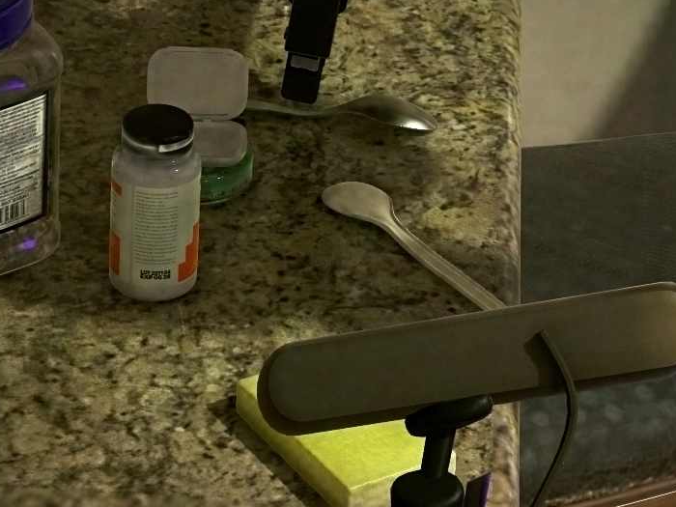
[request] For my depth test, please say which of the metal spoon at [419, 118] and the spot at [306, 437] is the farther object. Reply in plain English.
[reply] the metal spoon at [419, 118]
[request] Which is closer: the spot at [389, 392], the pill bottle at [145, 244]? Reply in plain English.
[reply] Looks like the spot at [389, 392].
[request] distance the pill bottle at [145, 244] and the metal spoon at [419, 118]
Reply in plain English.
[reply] About 0.9 feet, straight-line.
